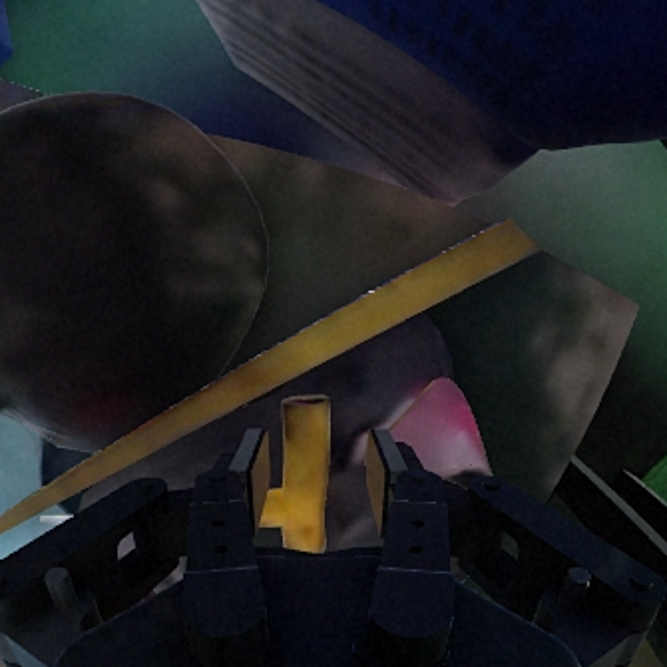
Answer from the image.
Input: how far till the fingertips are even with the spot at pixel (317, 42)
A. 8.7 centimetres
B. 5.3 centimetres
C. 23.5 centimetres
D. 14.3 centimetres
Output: C. 23.5 centimetres
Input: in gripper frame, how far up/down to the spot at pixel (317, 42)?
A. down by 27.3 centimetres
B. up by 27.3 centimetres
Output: B. up by 27.3 centimetres
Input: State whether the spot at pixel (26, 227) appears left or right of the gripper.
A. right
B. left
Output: B. left
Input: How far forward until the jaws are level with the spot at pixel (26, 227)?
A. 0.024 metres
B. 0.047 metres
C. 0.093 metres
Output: A. 0.024 metres
